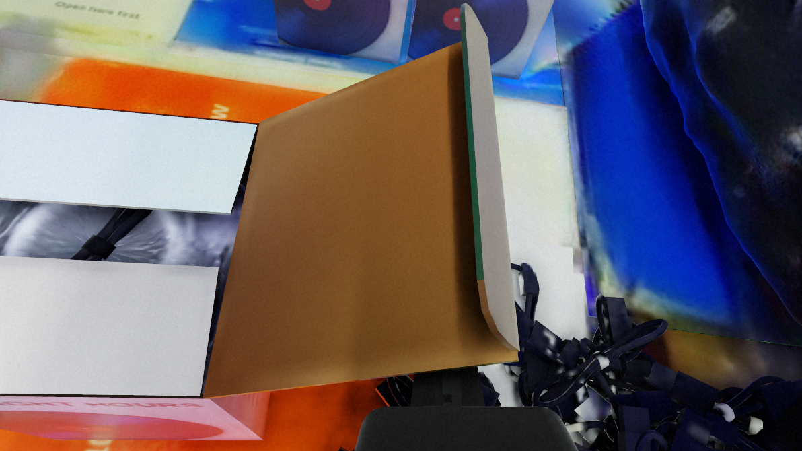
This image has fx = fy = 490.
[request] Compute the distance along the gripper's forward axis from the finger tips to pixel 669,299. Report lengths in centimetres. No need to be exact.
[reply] 15cm
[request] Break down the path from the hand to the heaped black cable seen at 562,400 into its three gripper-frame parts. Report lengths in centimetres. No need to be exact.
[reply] right: 6cm; down: 10cm; forward: 6cm
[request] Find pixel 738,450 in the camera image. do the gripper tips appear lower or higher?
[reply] higher
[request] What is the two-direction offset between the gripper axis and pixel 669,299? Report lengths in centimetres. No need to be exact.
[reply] right: 15cm; down: 10cm
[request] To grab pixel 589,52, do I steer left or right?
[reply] right
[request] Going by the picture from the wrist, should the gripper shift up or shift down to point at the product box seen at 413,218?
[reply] up
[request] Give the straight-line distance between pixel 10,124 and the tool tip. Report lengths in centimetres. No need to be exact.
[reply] 16cm
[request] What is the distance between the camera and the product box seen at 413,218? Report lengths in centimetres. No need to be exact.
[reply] 13cm
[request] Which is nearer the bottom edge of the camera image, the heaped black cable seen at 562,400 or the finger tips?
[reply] the heaped black cable seen at 562,400
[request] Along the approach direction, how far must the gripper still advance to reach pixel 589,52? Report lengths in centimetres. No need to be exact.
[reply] 33cm
